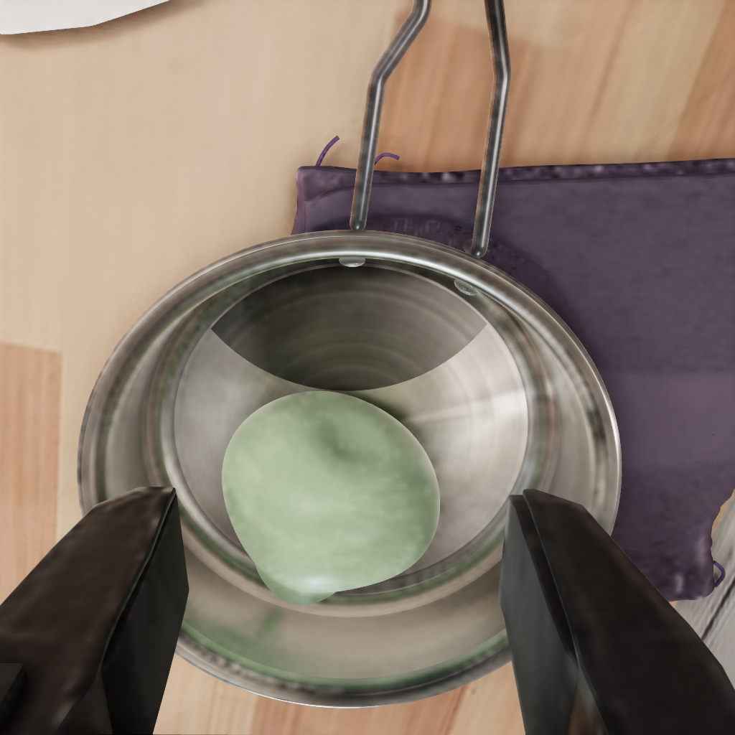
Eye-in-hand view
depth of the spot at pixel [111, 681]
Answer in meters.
0.077 m
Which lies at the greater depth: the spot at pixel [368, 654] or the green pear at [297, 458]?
the spot at pixel [368, 654]
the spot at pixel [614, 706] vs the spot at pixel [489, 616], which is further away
the spot at pixel [489, 616]
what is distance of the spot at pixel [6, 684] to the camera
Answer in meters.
0.068 m
